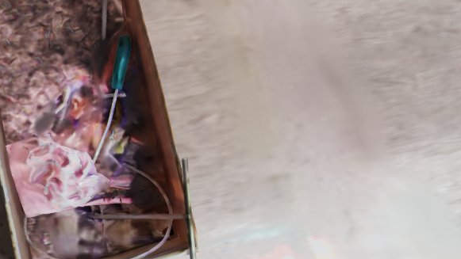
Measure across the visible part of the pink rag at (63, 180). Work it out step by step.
Actual size ≈ 11.2 cm
Endpoints: (58, 145), (68, 210)
Apparent size = √((68 − 58)² + (210 − 145)²) = 66 px
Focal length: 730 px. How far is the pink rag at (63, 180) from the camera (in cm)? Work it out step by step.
Depth = focal length × actual size / apparent size = 730 × 11.2 / 66 = 123.9 cm
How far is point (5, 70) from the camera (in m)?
1.277
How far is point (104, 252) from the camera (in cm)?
125.4
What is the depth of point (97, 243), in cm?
126.1
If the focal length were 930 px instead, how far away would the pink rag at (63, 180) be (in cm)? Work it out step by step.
Depth = focal length × actual size / apparent size = 930 × 11.2 / 66 = 157.8 cm
